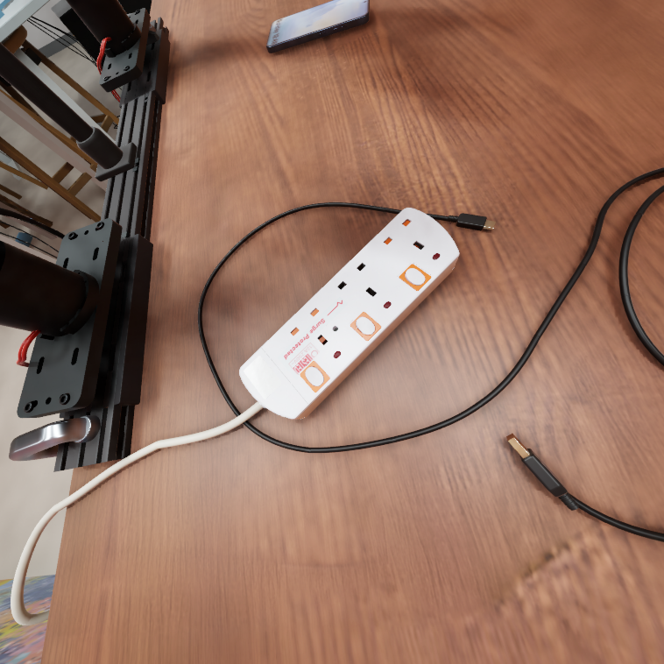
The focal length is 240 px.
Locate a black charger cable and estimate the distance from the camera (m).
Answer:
[478, 406], 0.166 m

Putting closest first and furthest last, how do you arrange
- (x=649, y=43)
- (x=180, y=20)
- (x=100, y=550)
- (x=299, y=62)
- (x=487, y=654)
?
(x=487, y=654) → (x=100, y=550) → (x=649, y=43) → (x=299, y=62) → (x=180, y=20)

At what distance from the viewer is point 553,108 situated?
0.23m

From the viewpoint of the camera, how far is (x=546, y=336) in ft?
0.57

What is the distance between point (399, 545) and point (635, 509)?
13.8 centimetres

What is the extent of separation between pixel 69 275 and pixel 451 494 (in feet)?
1.17

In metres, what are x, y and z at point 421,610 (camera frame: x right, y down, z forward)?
(0.055, 0.171, 0.144)

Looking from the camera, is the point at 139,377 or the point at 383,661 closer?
the point at 383,661

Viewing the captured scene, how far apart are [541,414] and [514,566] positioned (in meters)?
0.09

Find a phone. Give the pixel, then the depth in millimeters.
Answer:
(335, 17), 349 millimeters

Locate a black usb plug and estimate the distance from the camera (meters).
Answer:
(547, 479), 0.137 meters

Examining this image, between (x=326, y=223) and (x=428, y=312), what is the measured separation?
0.14 meters

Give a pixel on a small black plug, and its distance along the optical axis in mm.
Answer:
(475, 221), 206 mm

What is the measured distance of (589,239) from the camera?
18.7 centimetres

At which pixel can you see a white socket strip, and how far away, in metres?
(359,300), 0.186 metres

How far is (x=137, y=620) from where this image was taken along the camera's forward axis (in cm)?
17.7

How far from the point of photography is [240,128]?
13.21 inches

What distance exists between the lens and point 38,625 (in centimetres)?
68.6

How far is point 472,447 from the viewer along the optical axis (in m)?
0.16

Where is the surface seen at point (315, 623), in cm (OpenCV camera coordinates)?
(-1.0, 19.1, 15.3)

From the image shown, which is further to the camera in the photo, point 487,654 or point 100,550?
point 100,550

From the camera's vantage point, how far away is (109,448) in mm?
205

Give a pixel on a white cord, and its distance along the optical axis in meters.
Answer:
(17, 584), 0.210 meters
